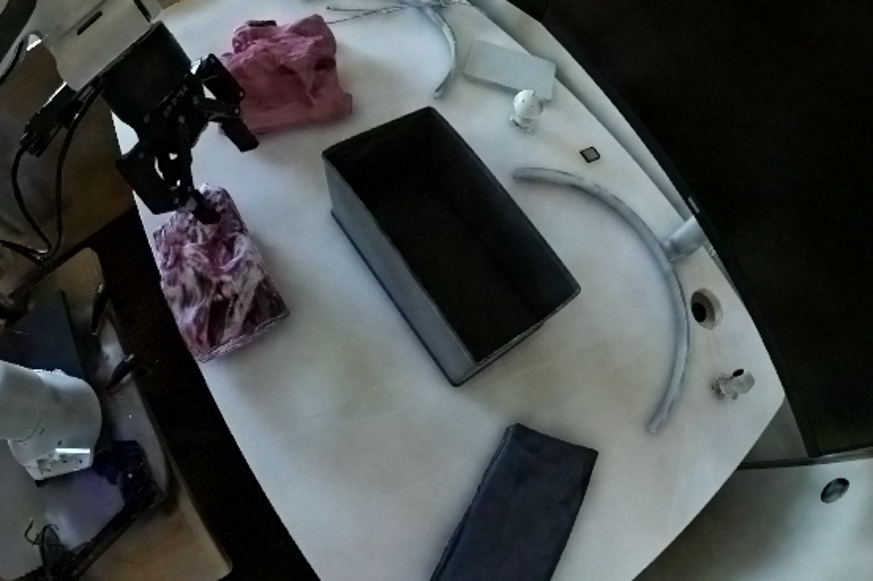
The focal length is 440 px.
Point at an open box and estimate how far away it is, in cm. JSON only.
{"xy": [450, 258], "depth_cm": 57.5}
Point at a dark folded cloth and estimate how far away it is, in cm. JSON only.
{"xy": [521, 513], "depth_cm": 43.2}
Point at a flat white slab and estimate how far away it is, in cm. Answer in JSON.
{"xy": [532, 76], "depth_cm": 70.5}
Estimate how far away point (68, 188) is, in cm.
107.5
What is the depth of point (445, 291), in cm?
55.8
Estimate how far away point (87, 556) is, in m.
0.52
